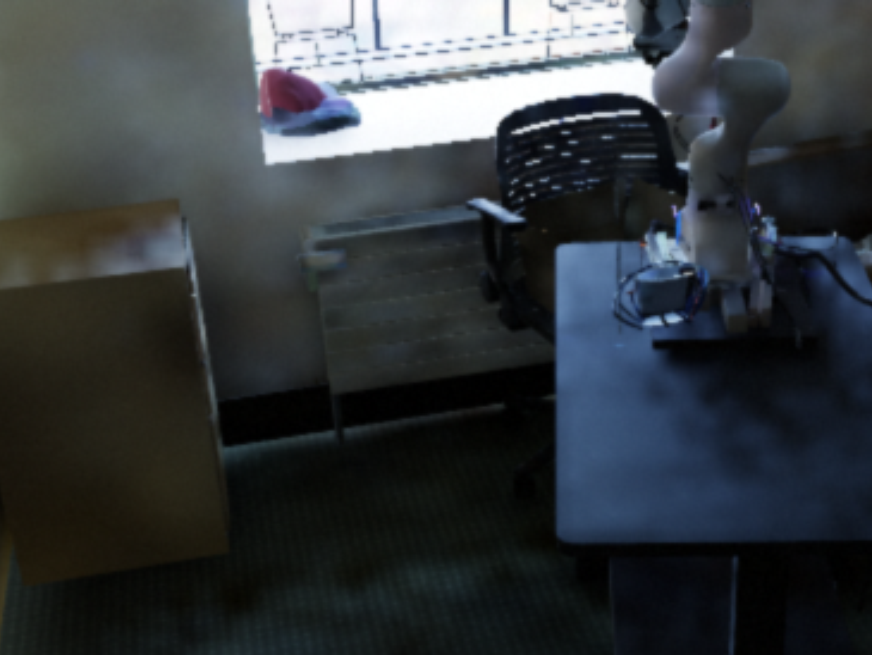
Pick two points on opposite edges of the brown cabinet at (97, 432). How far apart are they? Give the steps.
True span ≈ 84.2 cm
Opposite edges: (62, 213), (120, 571)
Apparent span = √((120 - 62)² + (571 - 213)²) = 363 px
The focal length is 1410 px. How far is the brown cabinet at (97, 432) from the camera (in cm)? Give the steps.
Depth = focal length · true span / apparent span = 1410 · 84.2 / 363 = 327.1 cm
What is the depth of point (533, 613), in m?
3.08
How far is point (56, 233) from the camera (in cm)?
320.8
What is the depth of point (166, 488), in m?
3.23
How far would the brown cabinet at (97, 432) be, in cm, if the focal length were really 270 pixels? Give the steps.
Depth = focal length · true span / apparent span = 270 · 84.2 / 363 = 62.6 cm
